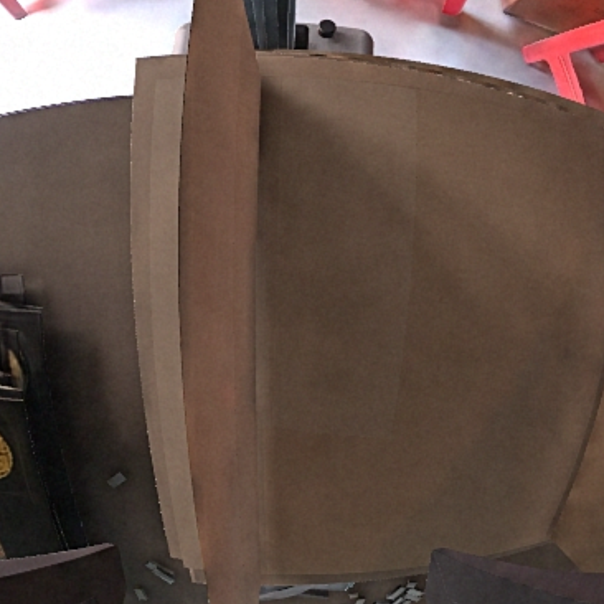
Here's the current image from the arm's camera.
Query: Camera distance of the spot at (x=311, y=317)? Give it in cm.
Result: about 23.3cm
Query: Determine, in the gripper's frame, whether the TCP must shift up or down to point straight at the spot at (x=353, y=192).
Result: up
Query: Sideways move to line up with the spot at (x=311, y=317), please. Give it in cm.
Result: 1.7cm right
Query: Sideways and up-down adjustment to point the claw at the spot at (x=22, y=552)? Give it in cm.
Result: 24.3cm left, 15.7cm down
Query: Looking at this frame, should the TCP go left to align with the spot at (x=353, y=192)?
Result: no
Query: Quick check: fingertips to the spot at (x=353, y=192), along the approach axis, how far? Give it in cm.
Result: about 14.1cm
